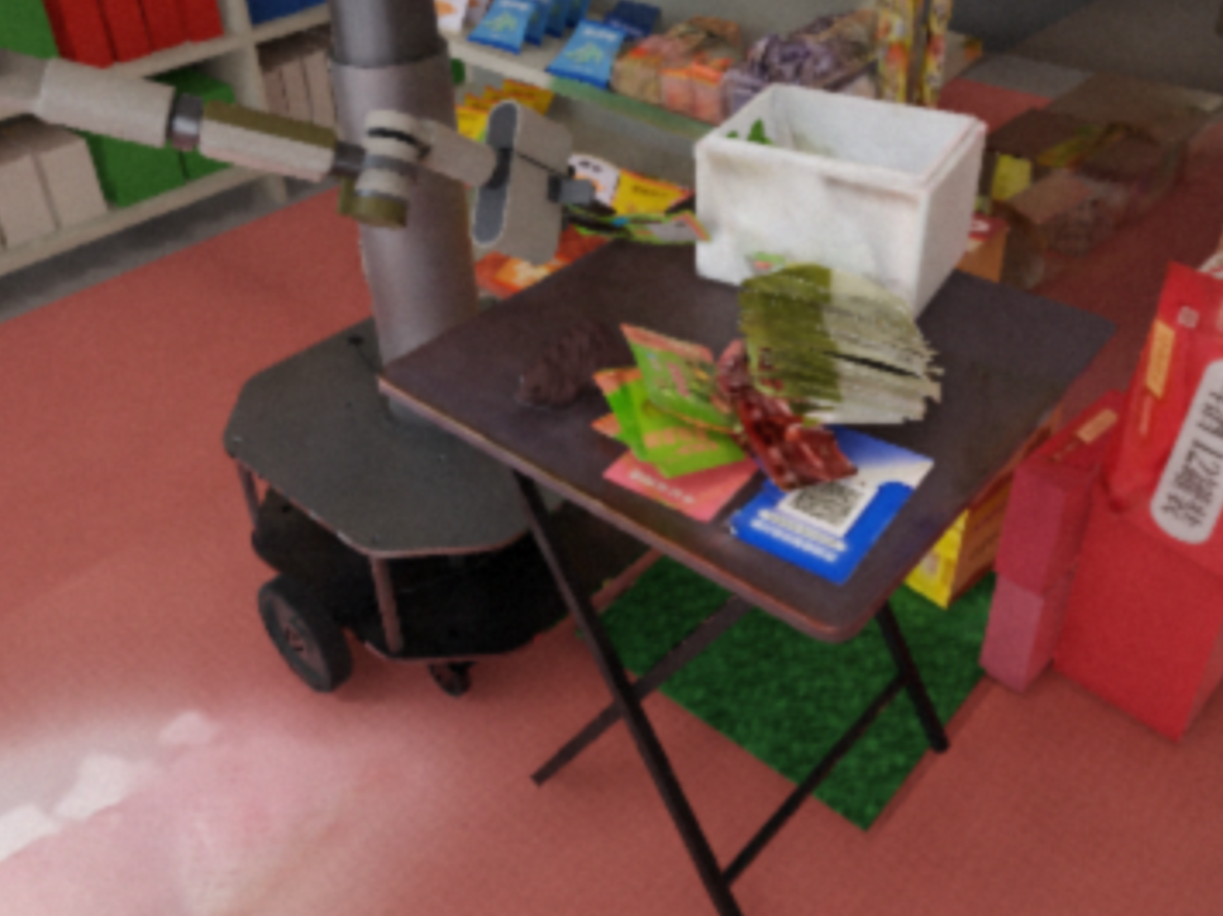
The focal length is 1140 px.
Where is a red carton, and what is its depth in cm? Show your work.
Position in the image: (1038, 535)
Edge pixels: (1025, 588), (1075, 417)
Size in the image = √((1075 - 1025)² + (588 - 417)²) = 178 px
Physical size ≈ 25.8 cm
Distance from the camera = focal length · physical size / size in the image = 1140 · 25.8 / 178 = 165.2 cm
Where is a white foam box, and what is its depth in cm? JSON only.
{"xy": [835, 194], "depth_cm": 124.3}
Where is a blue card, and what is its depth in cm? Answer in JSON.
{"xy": [769, 518], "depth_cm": 102.3}
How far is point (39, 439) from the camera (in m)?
2.391
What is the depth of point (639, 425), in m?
1.087
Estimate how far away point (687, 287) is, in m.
1.378
